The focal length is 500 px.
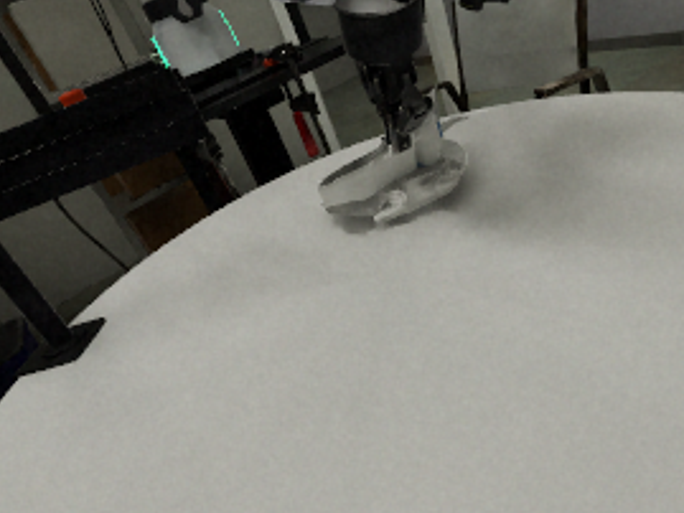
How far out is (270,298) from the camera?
0.55 m

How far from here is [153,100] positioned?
0.49m

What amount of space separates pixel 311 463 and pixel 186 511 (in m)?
0.09

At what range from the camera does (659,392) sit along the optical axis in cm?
29.1

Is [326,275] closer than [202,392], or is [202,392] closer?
[202,392]

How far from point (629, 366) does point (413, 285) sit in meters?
0.20

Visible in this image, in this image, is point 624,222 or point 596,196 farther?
point 596,196

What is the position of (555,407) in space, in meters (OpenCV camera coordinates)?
(0.133, 0.093, 0.309)

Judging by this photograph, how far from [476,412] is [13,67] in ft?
3.56

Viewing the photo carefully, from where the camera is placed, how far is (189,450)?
401 millimetres

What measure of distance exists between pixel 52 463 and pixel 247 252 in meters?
0.31

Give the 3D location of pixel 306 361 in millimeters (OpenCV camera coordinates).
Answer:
(-29, 89, 437)

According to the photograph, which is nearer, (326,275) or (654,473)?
(654,473)

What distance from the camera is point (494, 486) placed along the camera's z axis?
0.932 ft

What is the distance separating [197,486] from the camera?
1.207ft

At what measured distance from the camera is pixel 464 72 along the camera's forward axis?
1564mm

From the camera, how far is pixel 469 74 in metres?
1.55

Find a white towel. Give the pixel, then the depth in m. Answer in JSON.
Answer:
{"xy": [357, 189], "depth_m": 0.586}
